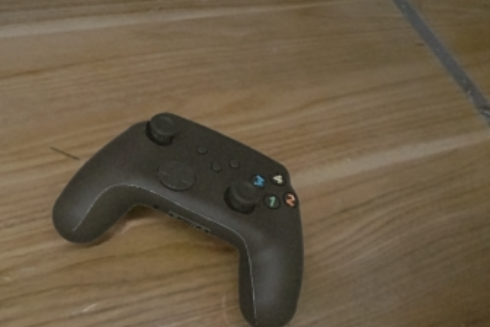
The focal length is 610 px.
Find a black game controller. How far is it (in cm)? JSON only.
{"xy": [202, 196], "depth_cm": 35.7}
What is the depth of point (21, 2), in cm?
47.3
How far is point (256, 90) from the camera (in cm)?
48.5
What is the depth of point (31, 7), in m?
0.473
